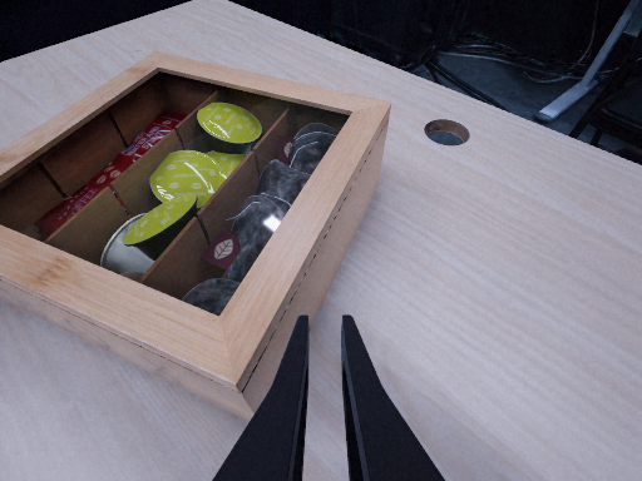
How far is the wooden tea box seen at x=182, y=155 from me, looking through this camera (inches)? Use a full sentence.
In this image, the depth of the wooden tea box seen at x=182, y=155 is roughly 9.5 inches.
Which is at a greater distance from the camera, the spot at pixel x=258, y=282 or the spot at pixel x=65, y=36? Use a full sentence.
Of the spot at pixel x=258, y=282 and the spot at pixel x=65, y=36, the one with the larger depth is the spot at pixel x=65, y=36.
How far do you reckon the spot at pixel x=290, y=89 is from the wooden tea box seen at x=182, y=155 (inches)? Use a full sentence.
The wooden tea box seen at x=182, y=155 lies at a distance from the spot at pixel x=290, y=89 of about 4.1 inches.
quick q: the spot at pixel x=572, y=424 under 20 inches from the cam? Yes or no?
Yes
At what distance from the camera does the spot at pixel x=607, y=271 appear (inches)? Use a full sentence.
The distance between the lens and the spot at pixel x=607, y=271 is 11.0 inches.
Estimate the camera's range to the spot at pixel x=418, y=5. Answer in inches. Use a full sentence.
The spot at pixel x=418, y=5 is at a depth of 58.4 inches.
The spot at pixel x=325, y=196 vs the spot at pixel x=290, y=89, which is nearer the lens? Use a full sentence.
When the spot at pixel x=325, y=196 and the spot at pixel x=290, y=89 are compared by distance to the camera, the closer is the spot at pixel x=325, y=196.
